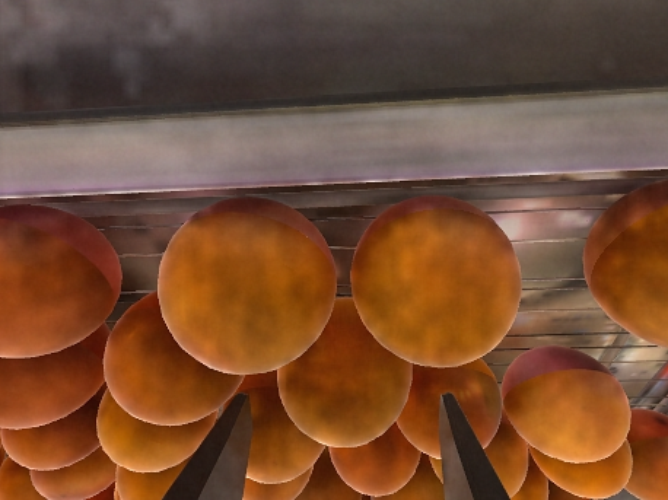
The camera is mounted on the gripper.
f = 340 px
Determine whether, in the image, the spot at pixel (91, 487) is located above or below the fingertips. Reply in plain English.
The spot at pixel (91, 487) appears below the fingertips in the image.
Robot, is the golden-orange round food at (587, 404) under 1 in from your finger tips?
No.
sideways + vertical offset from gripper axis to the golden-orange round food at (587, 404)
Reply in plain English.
In the end effector's frame, pointing the fingers straight at the golden-orange round food at (587, 404) calls for a shift of 7.1 cm to the right and 1.2 cm down.
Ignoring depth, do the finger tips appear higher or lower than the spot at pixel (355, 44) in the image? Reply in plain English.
The finger tips are lower in the image.
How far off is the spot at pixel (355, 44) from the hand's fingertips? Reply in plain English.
From the fingertips, the distance to the spot at pixel (355, 44) comes to 9.1 cm.
